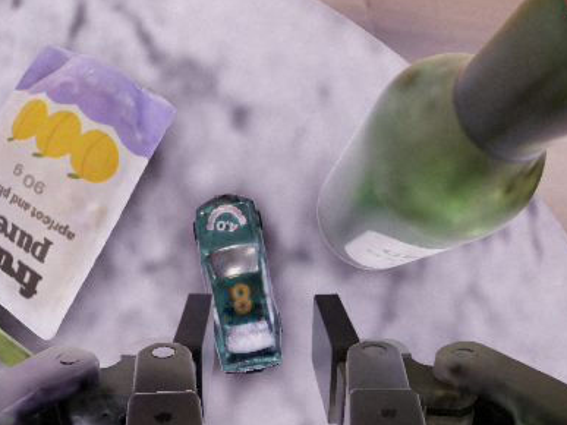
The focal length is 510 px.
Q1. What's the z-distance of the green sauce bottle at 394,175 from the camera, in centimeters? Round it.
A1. 11 centimeters

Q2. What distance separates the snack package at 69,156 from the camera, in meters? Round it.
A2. 0.18 meters

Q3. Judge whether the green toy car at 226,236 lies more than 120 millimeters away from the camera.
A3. Yes

